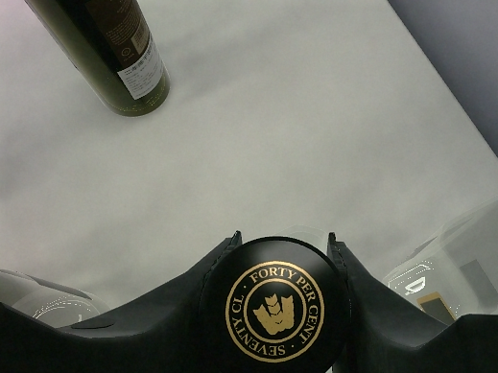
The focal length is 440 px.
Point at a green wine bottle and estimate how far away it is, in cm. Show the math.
Location: (114, 35)
Edges: (74, 66), (142, 15)
Span in pixels = √((142 − 74)² + (66 − 15)²) = 85 px
Physical span ≈ 7.5 cm
Distance from the camera = focal length × physical span / span in pixels = 440 × 7.5 / 85 = 38.8 cm
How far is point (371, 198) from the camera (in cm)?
44.4
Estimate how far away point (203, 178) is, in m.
0.445
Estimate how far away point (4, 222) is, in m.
0.423
